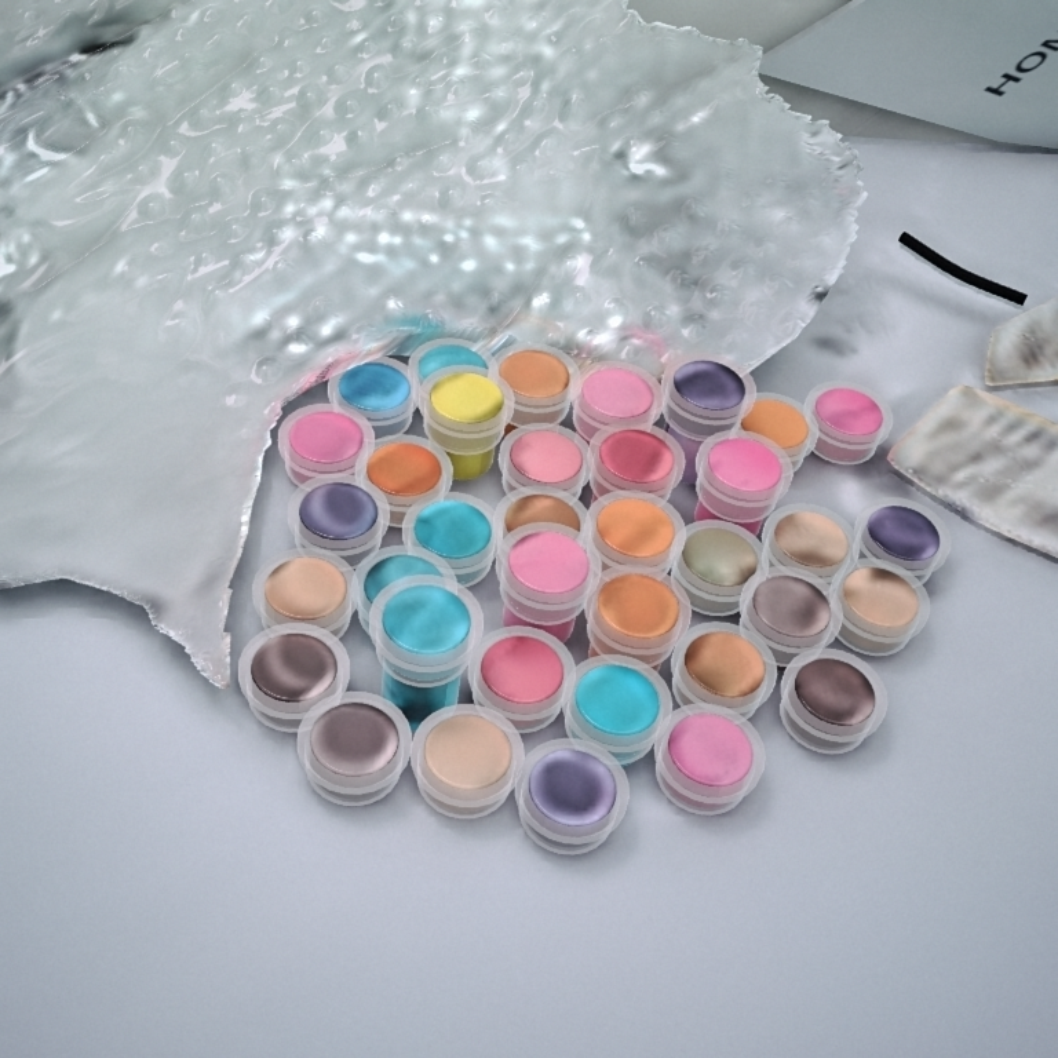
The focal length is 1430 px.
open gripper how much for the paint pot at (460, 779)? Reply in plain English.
The true width of the paint pot at (460, 779) is 25 millimeters.

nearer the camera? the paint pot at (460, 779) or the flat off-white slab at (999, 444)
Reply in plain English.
Between the paint pot at (460, 779) and the flat off-white slab at (999, 444), the one more in the foreground is the paint pot.

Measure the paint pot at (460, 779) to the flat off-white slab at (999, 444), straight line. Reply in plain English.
Straight-line distance, the paint pot at (460, 779) to the flat off-white slab at (999, 444): 201 millimeters.

